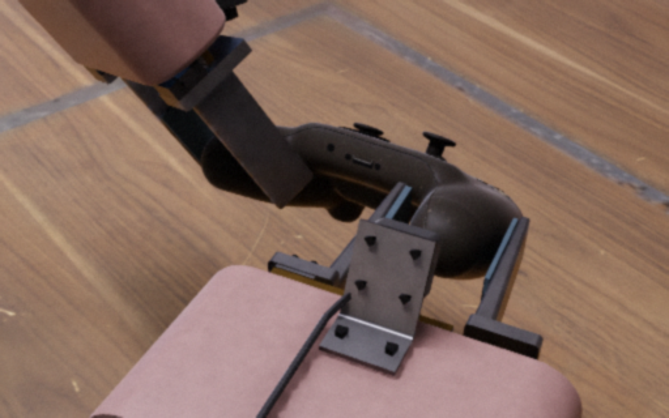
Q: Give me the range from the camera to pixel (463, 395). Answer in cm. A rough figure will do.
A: 31
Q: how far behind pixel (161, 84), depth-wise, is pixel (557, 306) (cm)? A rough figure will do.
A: 21
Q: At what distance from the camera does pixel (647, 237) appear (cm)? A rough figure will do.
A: 65
